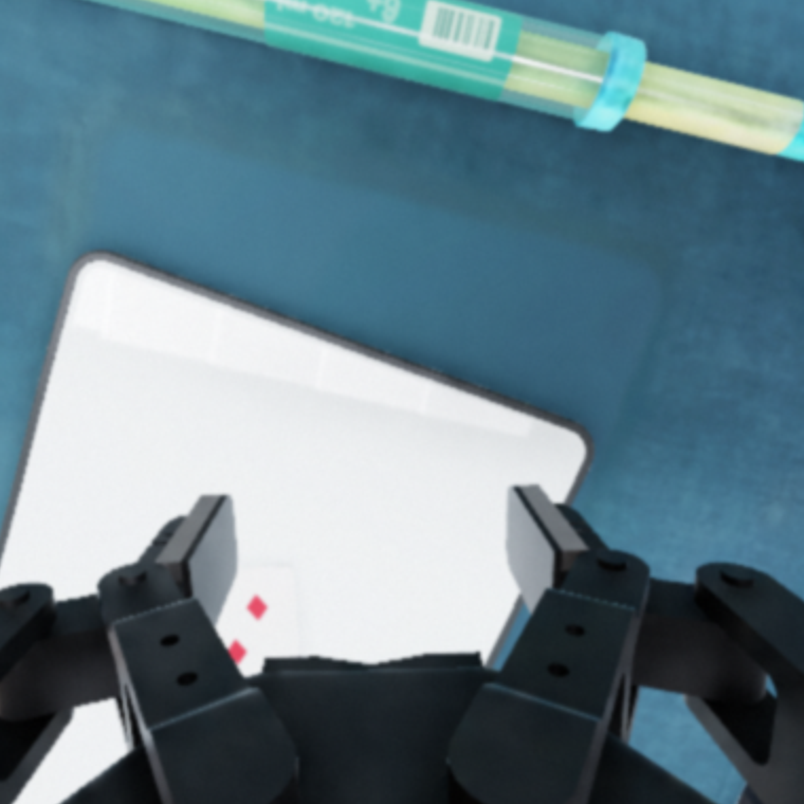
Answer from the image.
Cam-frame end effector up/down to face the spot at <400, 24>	Up.
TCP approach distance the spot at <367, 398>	10.1cm.
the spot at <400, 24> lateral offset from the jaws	1.0cm right.
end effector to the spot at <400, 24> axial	7.9cm.
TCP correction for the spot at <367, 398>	0.0cm left and 0.9cm up.
